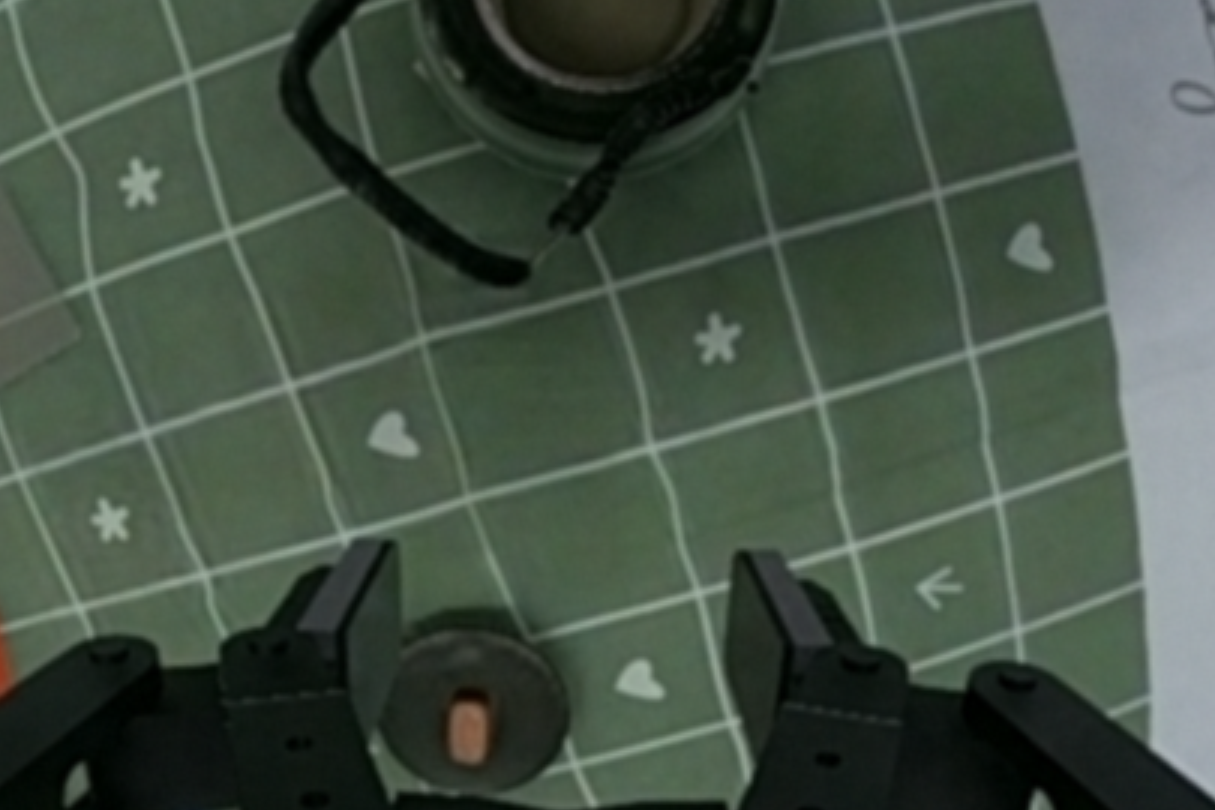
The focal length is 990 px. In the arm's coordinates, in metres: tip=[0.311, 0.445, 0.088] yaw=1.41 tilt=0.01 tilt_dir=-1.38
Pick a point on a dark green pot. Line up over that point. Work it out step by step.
Dark green pot: at (562, 142)
Going straight down, the gripper lands at: (569, 418)
Error right in the image ≈ -0.004 m
Error up in the image ≈ 0.074 m
Image right, in the arm's axes = (cos(yaw), sin(yaw)) = (cos(1.41), sin(1.41)) = (0.160, 0.987)
Image up, in the arm's axes = (-sin(yaw), cos(yaw)) = (-0.987, 0.160)
Move = error right · image right + error up · image up = -0.004 · (0.160, 0.987) + 0.074 · (-0.987, 0.160) = (-0.074, 0.008) m
New position = tip + move = (0.311, 0.445) + (-0.074, 0.008) = (0.237, 0.453) m
Distance to move = √((-0.074)² + 0.008²) = 0.074 m
Lined up before moving (within 0.02 m)? 0.074 ≥ 0.02, so no
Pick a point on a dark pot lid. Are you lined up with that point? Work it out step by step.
Dark pot lid: at (445, 706)
Going straight down, the gripper lands at: (569, 418)
Error right in the image ≈ -0.033 m
Error up in the image ≈ -0.084 m
Image right, in the arm's axes = (cos(yaw), sin(yaw)) = (cos(1.41), sin(1.41)) = (0.160, 0.987)
Image up, in the arm's axes = (-sin(yaw), cos(yaw)) = (-0.987, 0.160)
Move = error right · image right + error up · image up = -0.033 · (0.160, 0.987) + (-0.084) · (-0.987, 0.160) = (0.078, -0.046) m
New position = tip + move = (0.311, 0.445) + (0.078, -0.046) = (0.389, 0.399) m
Distance to move = √(0.078² + (-0.046)²) = 0.091 m
Lined up (within 0.02 m)? 0.091 ≥ 0.02, so no
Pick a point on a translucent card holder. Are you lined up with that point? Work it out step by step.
Translucent card holder: at (4, 307)
Going straight down, the gripper lands at: (569, 418)
Error right in the image ≈ -0.173 m
Error up in the image ≈ 0.029 m
Image right, in the arm's axes = (cos(yaw), sin(yaw)) = (cos(1.41), sin(1.41)) = (0.160, 0.987)
Image up, in the arm's axes = (-sin(yaw), cos(yaw)) = (-0.987, 0.160)
Move = error right · image right + error up · image up = -0.173 · (0.160, 0.987) + 0.029 · (-0.987, 0.160) = (-0.056, -0.166) m
New position = tip + move = (0.311, 0.445) + (-0.056, -0.166) = (0.255, 0.279) m
Distance to move = √((-0.056)² + (-0.166)²) = 0.175 m
Lined up (within 0.02 m)? 0.175 ≥ 0.02, so no
